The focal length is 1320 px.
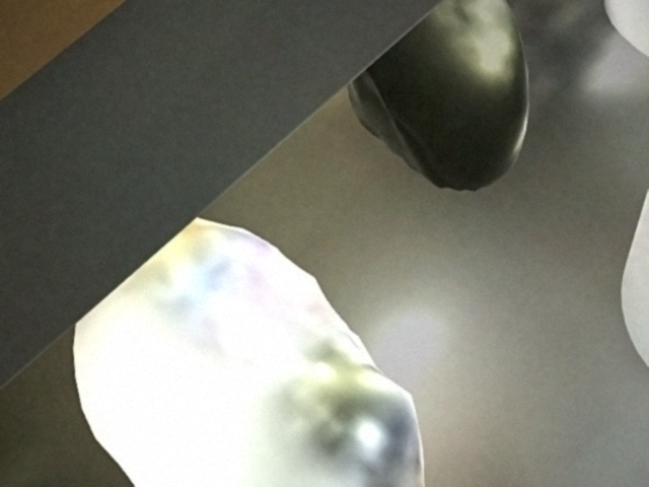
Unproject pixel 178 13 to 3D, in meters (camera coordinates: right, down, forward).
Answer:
(-0.031, -0.049, 0.281)

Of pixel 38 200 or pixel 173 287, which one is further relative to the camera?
pixel 173 287

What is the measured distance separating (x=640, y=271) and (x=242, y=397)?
0.132m

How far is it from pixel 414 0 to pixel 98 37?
0.109 metres

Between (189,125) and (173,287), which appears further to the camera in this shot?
(173,287)

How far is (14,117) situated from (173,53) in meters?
0.041

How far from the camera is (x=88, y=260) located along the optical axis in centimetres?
31.1

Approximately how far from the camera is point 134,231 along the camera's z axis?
31.8 cm

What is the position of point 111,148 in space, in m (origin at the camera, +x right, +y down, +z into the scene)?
(-0.047, -0.021, 0.292)

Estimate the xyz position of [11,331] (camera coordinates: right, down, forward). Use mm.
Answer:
(-72, 20, 305)

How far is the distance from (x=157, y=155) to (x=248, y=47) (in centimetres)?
3.3

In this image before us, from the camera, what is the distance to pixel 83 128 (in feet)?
0.921

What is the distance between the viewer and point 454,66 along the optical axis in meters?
0.444

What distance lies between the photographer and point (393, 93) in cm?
44.7

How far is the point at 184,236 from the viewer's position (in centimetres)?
38.9

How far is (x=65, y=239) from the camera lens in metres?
0.299

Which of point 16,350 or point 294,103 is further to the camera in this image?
point 294,103

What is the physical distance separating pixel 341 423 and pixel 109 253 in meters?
0.084

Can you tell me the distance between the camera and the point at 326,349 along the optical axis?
0.371m

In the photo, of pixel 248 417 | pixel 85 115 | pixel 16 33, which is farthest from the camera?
pixel 248 417

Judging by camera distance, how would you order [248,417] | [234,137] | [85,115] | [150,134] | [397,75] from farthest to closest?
[397,75] → [248,417] → [234,137] → [150,134] → [85,115]

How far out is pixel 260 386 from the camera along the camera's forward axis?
367 mm

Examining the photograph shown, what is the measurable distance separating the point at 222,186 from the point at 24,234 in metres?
0.062
